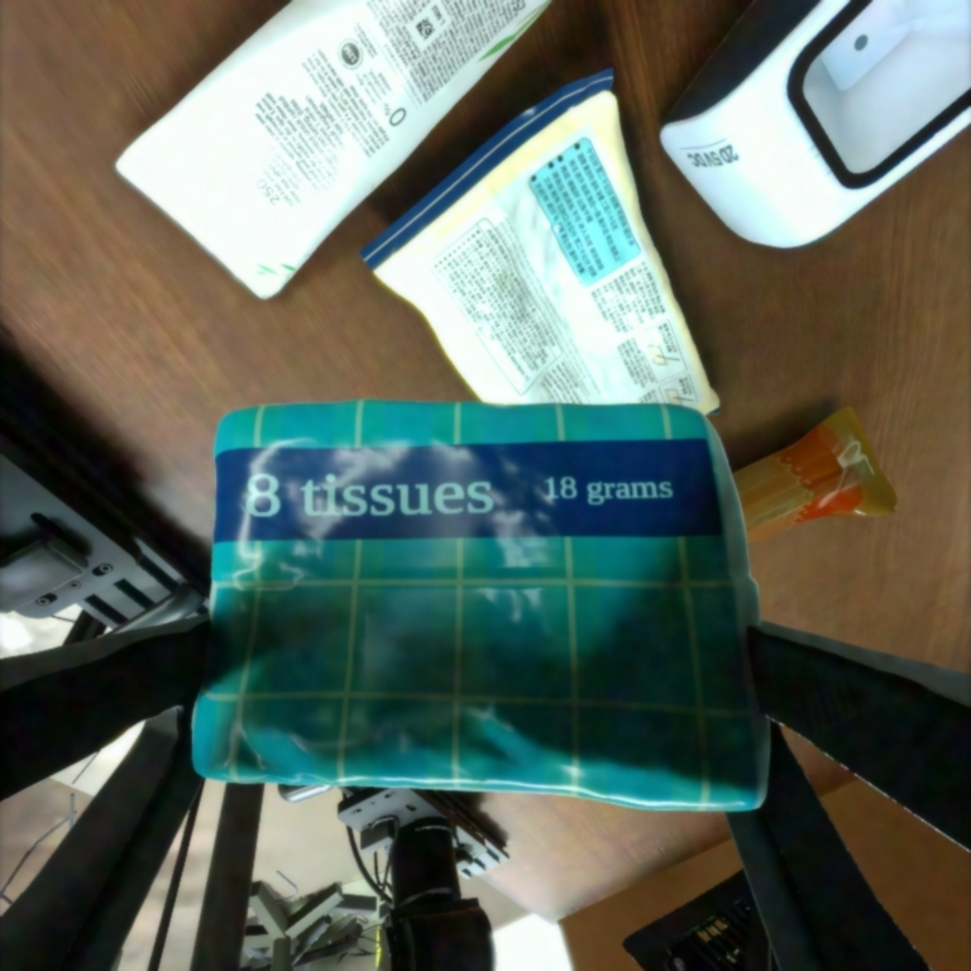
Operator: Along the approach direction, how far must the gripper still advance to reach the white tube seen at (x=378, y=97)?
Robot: Approximately 15.7 cm
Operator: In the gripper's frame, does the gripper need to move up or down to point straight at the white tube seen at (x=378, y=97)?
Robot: Up
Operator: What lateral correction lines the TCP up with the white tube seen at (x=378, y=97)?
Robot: Left by 3.7 cm
